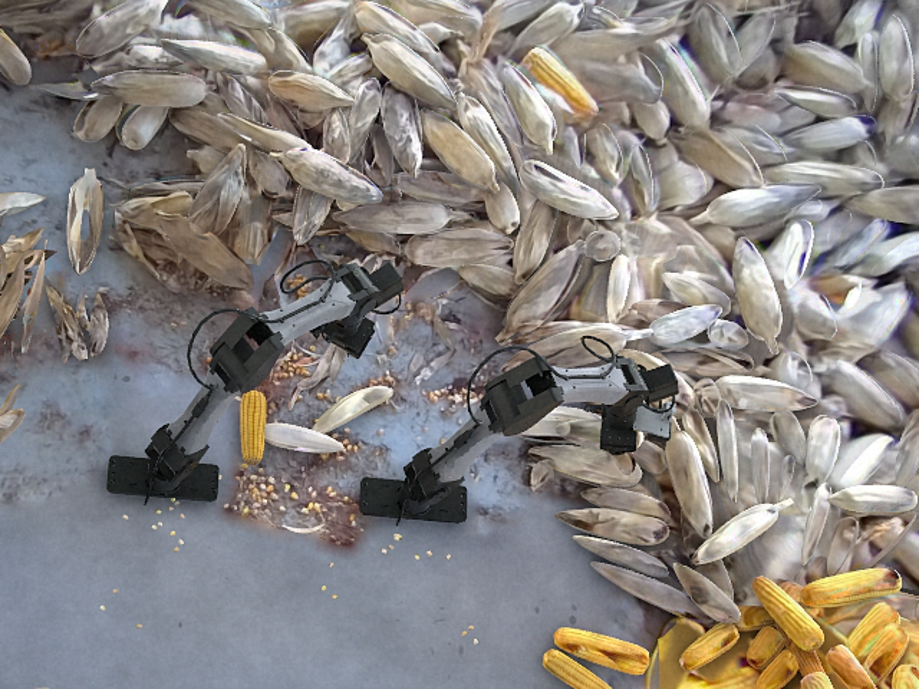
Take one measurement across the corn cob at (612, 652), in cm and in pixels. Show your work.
Physical size ~ 18.0 cm
Endpoints: (554, 633), (648, 664)
Size in pixels = sqrt((648 - 554)**2 + (664 - 633)**2) = 99 px
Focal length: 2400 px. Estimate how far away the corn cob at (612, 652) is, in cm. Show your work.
Depth = focal length * physical size / size in pixels = 2400 * 18.0 / 99 = 436.4 cm
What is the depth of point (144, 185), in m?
4.60
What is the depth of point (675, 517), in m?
4.53
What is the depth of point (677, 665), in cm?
440.5
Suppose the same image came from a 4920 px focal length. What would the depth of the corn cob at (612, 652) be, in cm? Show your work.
Depth = focal length * physical size / size in pixels = 4920 * 18.0 / 99 = 894.5 cm
